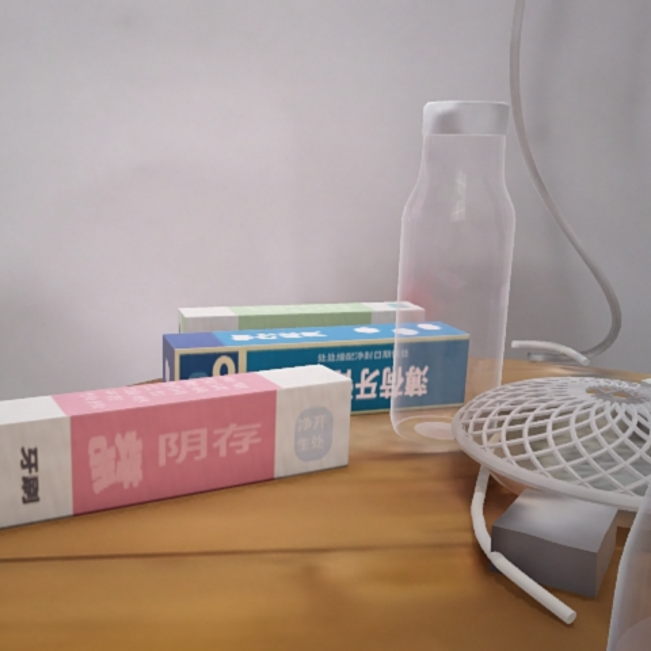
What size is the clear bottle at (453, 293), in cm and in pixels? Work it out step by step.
Real size: about 20.6 cm
Endpoints: (444, 447), (466, 100)
Size in the image = sqrt((466 - 444)^2 + (447 - 100)^2) = 348 px
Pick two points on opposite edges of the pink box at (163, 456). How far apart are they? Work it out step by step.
Real size: about 6.1 cm
Endpoints: (155, 384), (169, 498)
Size in the image = sqrt((169 - 155)^2 + (498 - 384)^2) = 115 px
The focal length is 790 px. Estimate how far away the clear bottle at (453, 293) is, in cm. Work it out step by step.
Depth = focal length * real size / size in the image = 790 * 20.6 / 348 = 46.8 cm
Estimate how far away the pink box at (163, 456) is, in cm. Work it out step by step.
Depth = focal length * real size / size in the image = 790 * 6.1 / 115 = 41.9 cm
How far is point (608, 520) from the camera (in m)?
0.347
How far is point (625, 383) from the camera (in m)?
0.467
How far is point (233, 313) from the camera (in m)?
0.599
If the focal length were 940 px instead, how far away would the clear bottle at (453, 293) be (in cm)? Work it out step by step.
Depth = focal length * real size / size in the image = 940 * 20.6 / 348 = 55.6 cm
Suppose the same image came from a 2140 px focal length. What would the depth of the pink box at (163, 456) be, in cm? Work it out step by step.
Depth = focal length * real size / size in the image = 2140 * 6.1 / 115 = 113.5 cm
